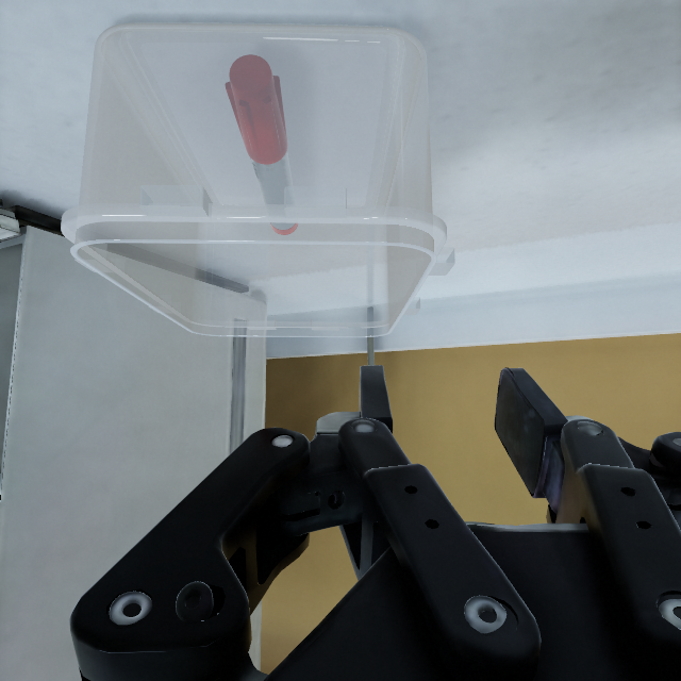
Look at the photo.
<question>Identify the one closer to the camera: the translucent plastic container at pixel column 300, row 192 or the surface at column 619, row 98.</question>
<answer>The translucent plastic container at pixel column 300, row 192.</answer>
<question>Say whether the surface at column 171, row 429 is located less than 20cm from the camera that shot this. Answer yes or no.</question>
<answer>No.</answer>
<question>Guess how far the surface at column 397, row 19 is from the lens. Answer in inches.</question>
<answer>About 7.0in.</answer>
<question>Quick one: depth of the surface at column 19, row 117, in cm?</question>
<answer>About 23.5cm.</answer>
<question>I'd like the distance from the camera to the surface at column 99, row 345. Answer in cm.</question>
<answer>About 35.5cm.</answer>
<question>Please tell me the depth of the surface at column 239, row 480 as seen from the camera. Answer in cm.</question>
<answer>About 10.2cm.</answer>
